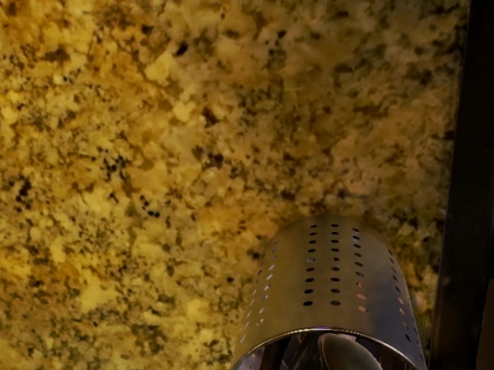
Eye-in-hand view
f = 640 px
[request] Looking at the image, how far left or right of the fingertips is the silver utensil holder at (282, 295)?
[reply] Right 3.7 centimeters.
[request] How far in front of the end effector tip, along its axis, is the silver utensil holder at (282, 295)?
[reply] 23.9 centimeters.
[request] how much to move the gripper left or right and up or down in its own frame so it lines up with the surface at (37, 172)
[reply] Left 15.1 centimeters, down 11.4 centimeters.
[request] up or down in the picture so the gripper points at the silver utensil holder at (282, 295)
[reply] Down.
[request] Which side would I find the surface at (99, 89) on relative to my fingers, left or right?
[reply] Left.
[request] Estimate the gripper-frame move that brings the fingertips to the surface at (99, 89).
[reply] Left 9.4 centimeters, down 4.5 centimeters, forward 39.3 centimeters.
